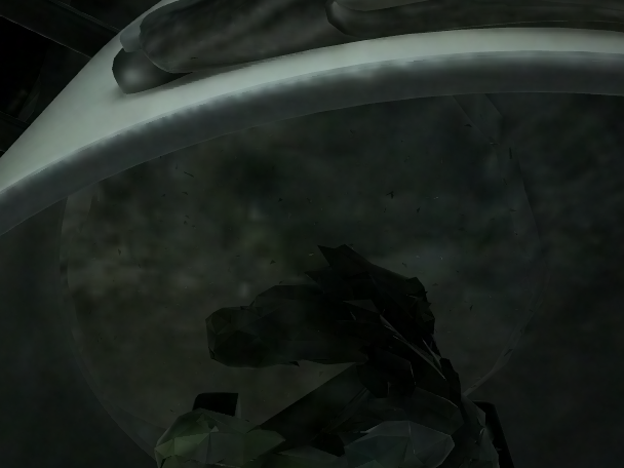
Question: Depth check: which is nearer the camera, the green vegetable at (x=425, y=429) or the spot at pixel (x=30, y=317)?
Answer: The green vegetable at (x=425, y=429).

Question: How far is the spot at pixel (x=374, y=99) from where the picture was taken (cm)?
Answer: Approximately 6.9 cm.

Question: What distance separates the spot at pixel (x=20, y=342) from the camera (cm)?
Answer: Approximately 18.6 cm.

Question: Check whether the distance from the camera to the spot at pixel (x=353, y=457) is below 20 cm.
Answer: Yes.

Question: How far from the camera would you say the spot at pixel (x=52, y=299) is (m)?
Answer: Approximately 0.196 m.

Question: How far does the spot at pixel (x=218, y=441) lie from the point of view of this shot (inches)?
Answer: Approximately 3.7 in.

